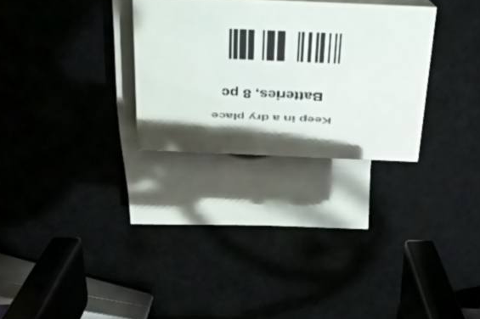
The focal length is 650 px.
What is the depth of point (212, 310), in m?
0.26
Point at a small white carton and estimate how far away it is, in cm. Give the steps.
Pixel: (189, 50)
Edges: (134, 67), (428, 80)
Apparent span = sqrt((428 - 134)^2 + (80 - 67)^2) = 294 px
Actual span: about 8.7 cm
Distance = focal length * actual span / apparent span = 650 * 8.7 / 294 = 19.2 cm
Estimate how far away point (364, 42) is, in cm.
19.0
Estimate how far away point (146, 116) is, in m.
0.20
